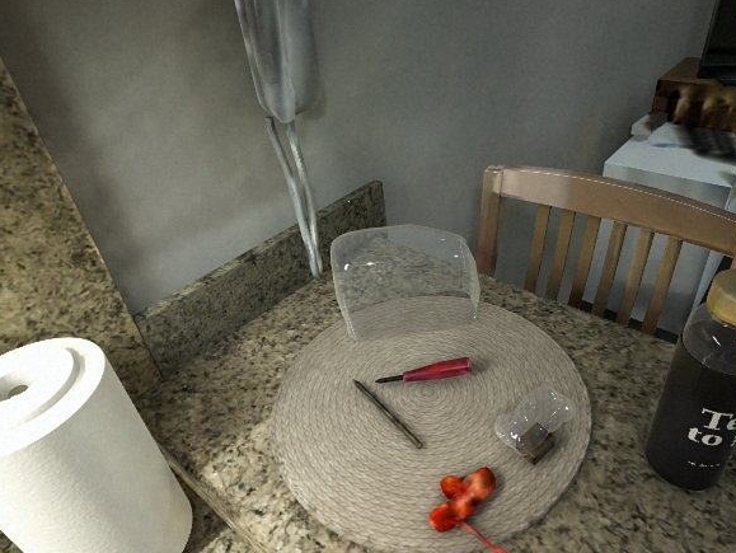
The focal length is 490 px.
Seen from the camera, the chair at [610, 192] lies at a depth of 81.2 centimetres.
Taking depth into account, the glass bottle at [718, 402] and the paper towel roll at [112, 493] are 55.6 centimetres apart.
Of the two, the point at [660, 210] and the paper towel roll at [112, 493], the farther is the point at [660, 210].
